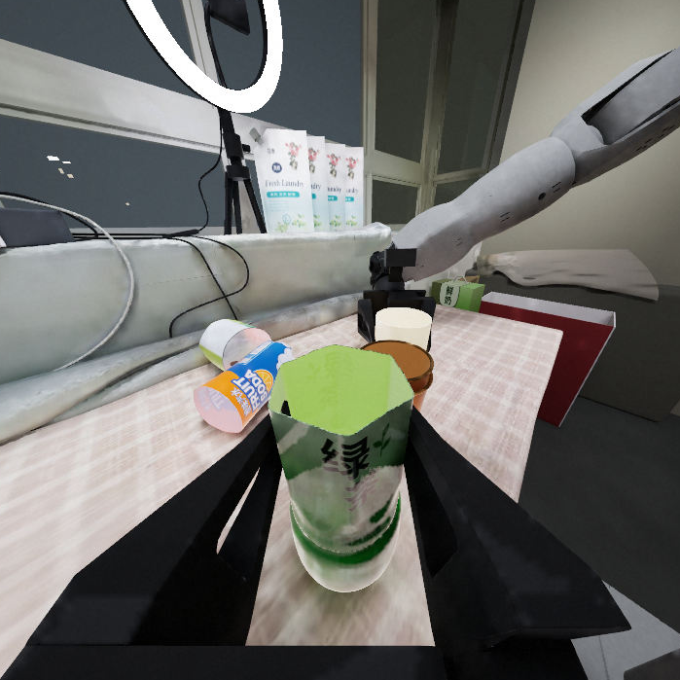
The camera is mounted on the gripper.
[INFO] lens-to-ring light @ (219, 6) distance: 355 mm
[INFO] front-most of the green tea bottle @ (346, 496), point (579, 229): the green tea bottle @ (346, 496)
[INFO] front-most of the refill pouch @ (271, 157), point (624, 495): the refill pouch @ (271, 157)
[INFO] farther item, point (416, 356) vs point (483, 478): point (416, 356)
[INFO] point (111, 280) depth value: 328 mm
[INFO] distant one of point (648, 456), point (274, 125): point (274, 125)
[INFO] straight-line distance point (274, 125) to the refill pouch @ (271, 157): 841 mm
